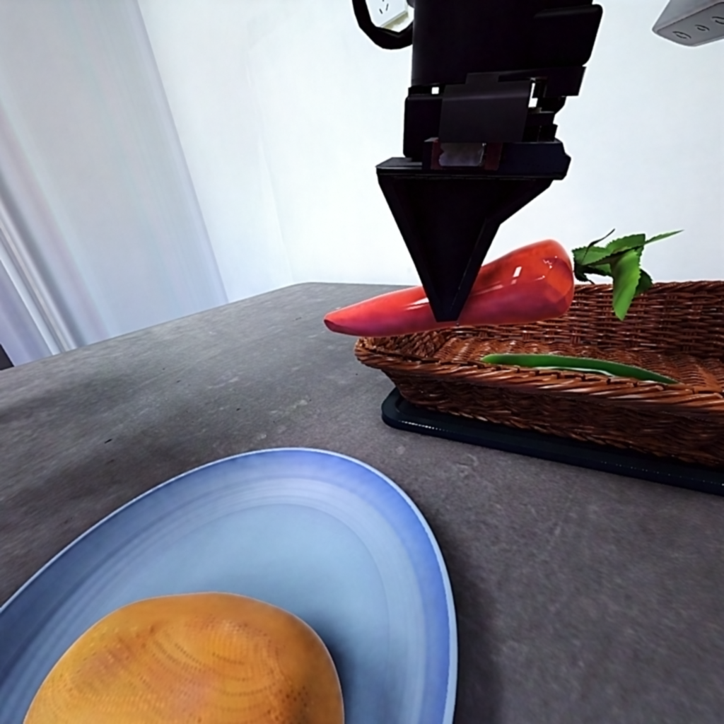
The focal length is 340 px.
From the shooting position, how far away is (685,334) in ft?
0.917

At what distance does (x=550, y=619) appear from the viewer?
0.457ft

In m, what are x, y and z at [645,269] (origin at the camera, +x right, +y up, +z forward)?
(0.407, 0.133, 0.485)

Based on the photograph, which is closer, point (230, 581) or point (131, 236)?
point (230, 581)

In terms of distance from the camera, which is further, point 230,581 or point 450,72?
point 230,581

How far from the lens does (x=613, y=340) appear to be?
11.90 inches

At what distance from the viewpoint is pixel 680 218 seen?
17.38 inches

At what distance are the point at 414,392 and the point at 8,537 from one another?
296 millimetres

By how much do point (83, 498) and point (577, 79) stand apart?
363 millimetres

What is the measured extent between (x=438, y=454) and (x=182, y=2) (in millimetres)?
1355

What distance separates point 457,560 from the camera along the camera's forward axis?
0.550 feet

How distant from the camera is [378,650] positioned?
5.27 inches

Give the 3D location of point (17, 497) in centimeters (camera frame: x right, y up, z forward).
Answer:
(-26.8, -10.5, 26.2)

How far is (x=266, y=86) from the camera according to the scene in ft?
2.728

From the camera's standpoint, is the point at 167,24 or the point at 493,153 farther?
the point at 167,24

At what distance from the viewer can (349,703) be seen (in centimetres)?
12.0

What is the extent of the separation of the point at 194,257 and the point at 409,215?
1.384 metres
